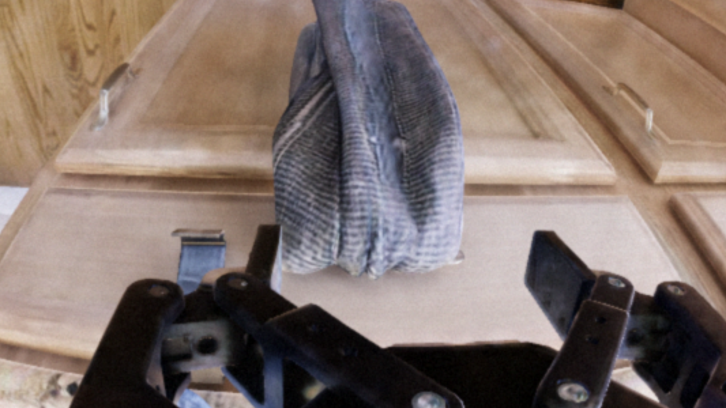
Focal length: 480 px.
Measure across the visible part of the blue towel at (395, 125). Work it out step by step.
Real size ~ 11.9 cm
Edges: (277, 125), (460, 125)
Size in the image = 460 - 277 = 183 px
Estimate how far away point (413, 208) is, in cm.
25.7
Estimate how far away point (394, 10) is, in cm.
45.1
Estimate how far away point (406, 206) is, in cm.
25.9
